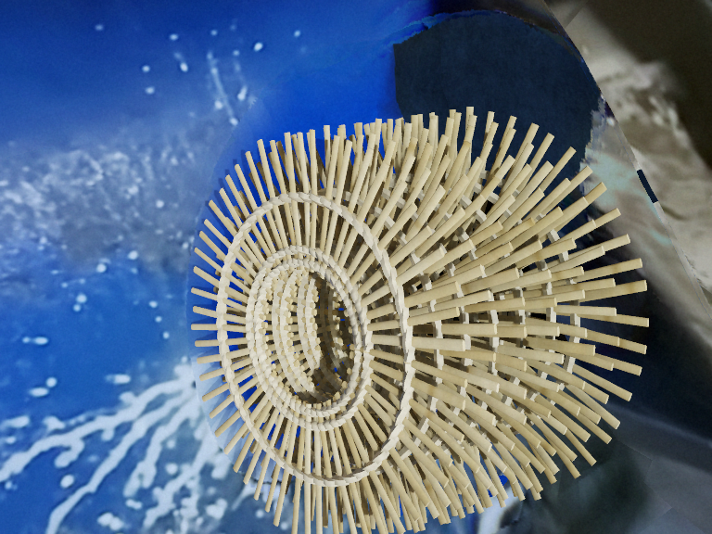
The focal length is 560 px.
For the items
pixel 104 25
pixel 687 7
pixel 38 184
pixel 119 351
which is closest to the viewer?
pixel 104 25

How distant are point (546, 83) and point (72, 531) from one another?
0.473 m

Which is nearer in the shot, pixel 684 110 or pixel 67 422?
pixel 67 422

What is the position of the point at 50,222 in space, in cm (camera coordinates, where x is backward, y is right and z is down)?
(-42.5, -23.3, -3.4)

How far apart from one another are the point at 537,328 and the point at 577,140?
19.6 cm

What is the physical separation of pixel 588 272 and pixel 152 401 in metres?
0.331

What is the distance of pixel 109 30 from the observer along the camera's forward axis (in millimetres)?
376

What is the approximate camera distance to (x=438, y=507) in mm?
323

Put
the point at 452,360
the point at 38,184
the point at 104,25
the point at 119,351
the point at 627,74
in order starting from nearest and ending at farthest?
the point at 452,360 < the point at 104,25 < the point at 38,184 < the point at 119,351 < the point at 627,74

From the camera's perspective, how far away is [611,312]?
0.289 m

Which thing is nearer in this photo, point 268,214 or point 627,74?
point 268,214

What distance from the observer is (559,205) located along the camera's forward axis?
18.27 inches

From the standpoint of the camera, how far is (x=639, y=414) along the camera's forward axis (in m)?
0.411

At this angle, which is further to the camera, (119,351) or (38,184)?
(119,351)

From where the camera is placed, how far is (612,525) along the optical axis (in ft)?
1.254

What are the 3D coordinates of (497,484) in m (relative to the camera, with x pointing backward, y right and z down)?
(-0.328, 0.083, 0.128)

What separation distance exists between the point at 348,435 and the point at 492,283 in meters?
0.130

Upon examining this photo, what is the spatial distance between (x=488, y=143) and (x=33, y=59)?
300mm

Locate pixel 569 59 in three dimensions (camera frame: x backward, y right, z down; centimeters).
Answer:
(-38.9, 14.9, -14.4)

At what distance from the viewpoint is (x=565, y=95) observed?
40.6 centimetres

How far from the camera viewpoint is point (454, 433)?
27.4 centimetres

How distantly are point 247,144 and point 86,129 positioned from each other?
4.84 inches

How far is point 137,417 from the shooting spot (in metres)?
0.430
